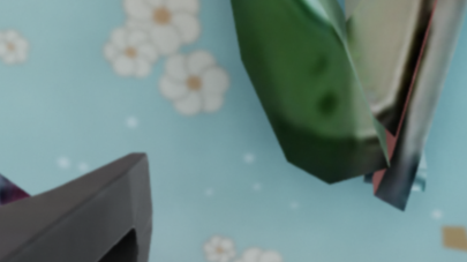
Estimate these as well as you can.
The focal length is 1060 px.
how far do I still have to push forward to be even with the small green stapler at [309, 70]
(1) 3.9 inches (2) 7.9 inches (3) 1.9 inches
(3) 1.9 inches
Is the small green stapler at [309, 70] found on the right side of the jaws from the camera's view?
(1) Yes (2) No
(2) No
